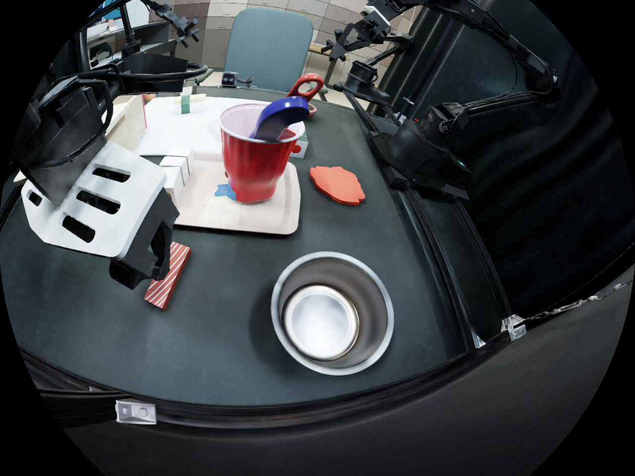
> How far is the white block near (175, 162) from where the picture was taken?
Roughly 0.242 m.
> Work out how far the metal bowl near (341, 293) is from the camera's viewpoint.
Roughly 0.253 m.
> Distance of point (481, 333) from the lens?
Roughly 0.281 m.
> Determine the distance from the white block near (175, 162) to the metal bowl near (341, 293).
Roughly 0.277 m.
